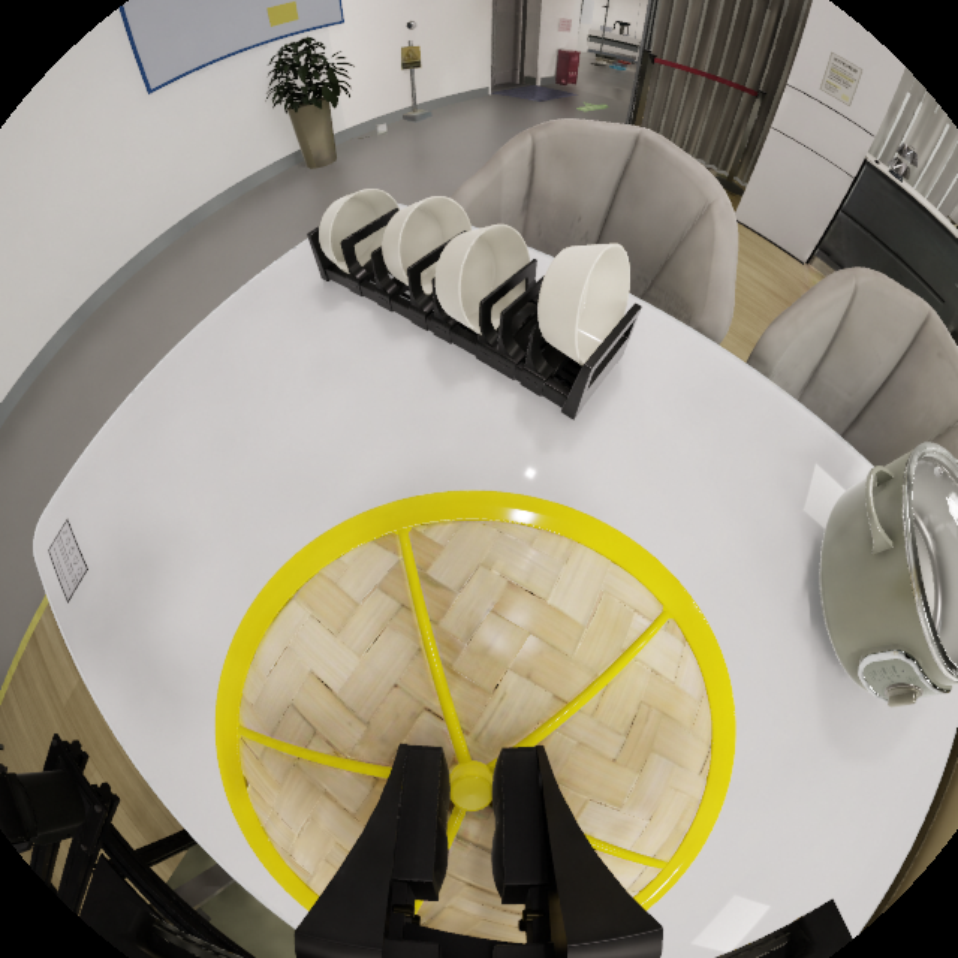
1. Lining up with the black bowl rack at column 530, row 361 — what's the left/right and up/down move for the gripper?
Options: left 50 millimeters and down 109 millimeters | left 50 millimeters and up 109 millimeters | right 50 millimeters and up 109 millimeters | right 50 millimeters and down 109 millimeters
right 50 millimeters and up 109 millimeters
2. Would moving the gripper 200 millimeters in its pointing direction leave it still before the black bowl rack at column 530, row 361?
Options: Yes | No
Yes
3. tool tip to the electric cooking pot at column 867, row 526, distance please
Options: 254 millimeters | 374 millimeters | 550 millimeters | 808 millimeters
374 millimeters
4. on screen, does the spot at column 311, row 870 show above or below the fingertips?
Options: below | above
below
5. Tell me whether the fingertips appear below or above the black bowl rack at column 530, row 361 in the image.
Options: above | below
below
